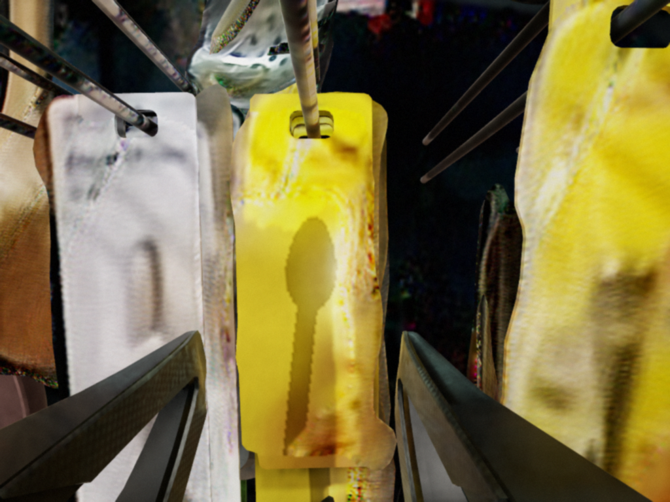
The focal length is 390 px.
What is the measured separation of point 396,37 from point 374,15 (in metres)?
0.024

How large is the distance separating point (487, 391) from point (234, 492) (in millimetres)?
109

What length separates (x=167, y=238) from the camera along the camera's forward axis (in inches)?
5.76

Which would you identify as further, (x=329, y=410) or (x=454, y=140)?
(x=454, y=140)

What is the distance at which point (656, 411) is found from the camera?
0.331 feet

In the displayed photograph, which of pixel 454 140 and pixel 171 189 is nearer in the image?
pixel 171 189

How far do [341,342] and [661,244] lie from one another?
10.0 cm

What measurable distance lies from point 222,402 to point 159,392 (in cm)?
8.3

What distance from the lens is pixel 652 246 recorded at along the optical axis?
98 millimetres

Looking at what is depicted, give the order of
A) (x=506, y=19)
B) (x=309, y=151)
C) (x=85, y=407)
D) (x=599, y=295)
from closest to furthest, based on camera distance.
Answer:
(x=85, y=407) → (x=599, y=295) → (x=309, y=151) → (x=506, y=19)

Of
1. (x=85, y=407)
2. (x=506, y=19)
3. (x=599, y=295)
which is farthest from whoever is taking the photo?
(x=506, y=19)

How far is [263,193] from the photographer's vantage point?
0.143 meters

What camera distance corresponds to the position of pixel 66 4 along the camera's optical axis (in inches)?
12.23

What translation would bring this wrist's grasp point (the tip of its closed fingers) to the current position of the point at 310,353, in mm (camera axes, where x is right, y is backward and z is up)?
(0, -43, -11)

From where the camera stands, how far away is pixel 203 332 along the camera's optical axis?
0.149 metres

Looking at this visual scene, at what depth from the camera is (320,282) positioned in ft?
0.480

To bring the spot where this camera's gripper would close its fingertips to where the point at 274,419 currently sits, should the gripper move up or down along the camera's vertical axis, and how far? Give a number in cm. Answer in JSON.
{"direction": "down", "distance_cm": 3.7}

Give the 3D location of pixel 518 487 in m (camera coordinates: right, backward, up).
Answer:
(0.021, -0.046, -0.028)

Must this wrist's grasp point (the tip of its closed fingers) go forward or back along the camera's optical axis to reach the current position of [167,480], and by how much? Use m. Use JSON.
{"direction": "back", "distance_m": 0.018}

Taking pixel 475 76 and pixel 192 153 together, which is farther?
pixel 475 76

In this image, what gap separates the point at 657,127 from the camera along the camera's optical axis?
96 mm

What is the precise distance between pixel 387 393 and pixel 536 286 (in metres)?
0.101

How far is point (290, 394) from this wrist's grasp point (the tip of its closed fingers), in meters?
0.052

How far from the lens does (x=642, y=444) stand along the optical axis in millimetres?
101

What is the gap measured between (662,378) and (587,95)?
0.074 metres

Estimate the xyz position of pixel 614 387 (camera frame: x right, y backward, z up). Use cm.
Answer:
(7.2, -10.1, -3.5)

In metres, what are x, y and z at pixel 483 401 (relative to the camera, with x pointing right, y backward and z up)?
(0.025, -0.067, -0.026)
